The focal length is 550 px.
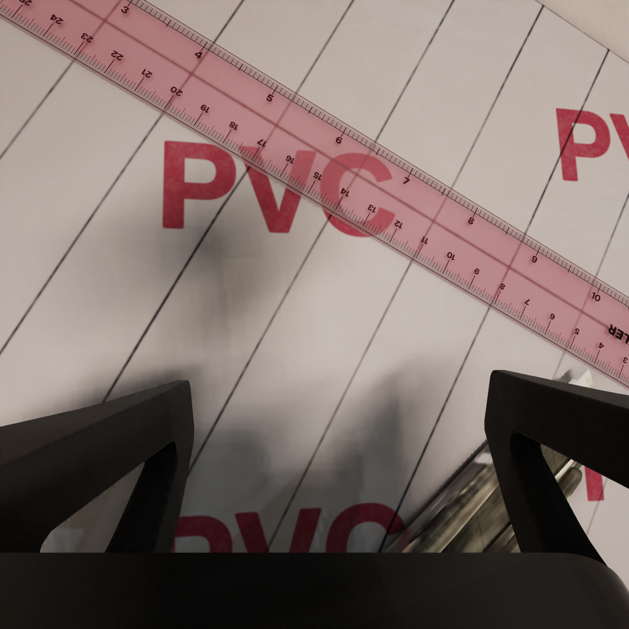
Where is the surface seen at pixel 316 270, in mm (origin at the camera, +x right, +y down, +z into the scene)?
(1, -14, 170)

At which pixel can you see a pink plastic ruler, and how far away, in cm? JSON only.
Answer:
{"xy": [257, 112], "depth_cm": 17.2}

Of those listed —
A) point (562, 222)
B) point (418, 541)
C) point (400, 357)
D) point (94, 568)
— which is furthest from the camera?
point (562, 222)

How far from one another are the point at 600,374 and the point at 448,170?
8.6 centimetres

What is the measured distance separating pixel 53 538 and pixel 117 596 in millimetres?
129

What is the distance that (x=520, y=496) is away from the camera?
0.098 m

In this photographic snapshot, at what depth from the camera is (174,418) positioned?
0.336 ft

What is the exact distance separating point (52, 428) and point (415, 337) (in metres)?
0.124

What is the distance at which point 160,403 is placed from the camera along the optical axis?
9.4 centimetres

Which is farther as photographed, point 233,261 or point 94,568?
point 233,261

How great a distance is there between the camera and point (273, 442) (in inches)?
6.26

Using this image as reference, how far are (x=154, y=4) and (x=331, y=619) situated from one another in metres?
0.189

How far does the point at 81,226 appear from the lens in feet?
0.516

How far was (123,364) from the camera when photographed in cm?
15.4

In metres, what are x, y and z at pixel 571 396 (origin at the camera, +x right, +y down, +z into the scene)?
(0.037, 0.012, 0.080)

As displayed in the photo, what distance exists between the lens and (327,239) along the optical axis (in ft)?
0.565

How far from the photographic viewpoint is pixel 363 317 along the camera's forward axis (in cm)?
17.1

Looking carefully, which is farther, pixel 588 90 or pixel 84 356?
pixel 588 90
